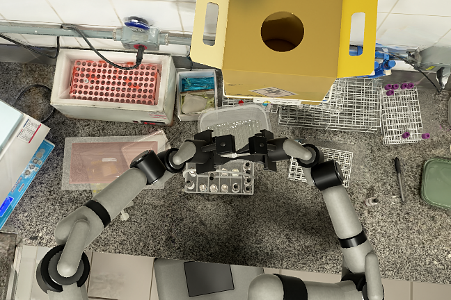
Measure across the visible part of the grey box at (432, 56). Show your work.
True span ≈ 6.4 cm
Edge pixels: (431, 71), (433, 45)
Apparent span = √((433 − 431)² + (71 − 45)²) = 26 px
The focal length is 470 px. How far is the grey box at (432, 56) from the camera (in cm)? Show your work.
Depth = focal length × true span / apparent span = 470 × 6.4 / 26 = 115.7 cm
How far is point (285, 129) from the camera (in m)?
1.46
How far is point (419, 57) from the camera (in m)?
1.16
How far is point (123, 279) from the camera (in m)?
2.24
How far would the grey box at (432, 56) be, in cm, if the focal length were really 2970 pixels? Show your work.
Depth = focal length × true span / apparent span = 2970 × 6.4 / 26 = 731.1 cm
